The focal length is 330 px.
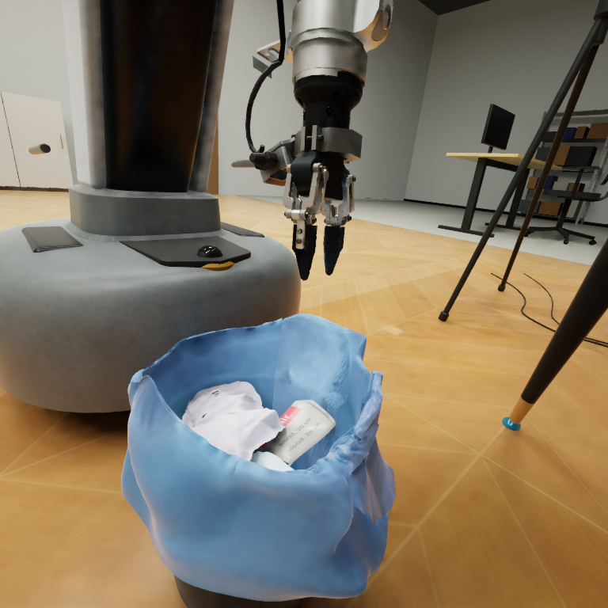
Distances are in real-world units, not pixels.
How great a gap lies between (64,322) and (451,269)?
1.781m

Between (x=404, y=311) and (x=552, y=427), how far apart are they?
1.858 ft

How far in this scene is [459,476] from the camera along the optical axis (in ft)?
1.657

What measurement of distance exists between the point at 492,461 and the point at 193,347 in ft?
1.658

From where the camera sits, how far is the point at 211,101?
1.892 ft

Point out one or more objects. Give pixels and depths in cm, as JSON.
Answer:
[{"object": "trash bin", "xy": [251, 514], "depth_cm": 21.0}]

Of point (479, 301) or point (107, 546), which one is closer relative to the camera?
point (107, 546)

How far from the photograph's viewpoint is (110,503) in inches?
16.51

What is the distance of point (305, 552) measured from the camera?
206 millimetres

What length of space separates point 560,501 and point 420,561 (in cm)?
25.2

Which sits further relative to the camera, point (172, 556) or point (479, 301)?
point (479, 301)

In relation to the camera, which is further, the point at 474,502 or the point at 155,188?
the point at 155,188

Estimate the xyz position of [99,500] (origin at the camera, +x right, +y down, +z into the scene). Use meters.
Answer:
(-0.260, 0.250, 0.422)

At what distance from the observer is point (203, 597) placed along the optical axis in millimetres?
294

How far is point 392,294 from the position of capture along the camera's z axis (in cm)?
131.0

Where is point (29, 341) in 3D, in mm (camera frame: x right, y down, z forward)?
(-339, 46, 410)

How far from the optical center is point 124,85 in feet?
1.559

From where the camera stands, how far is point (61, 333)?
405 mm
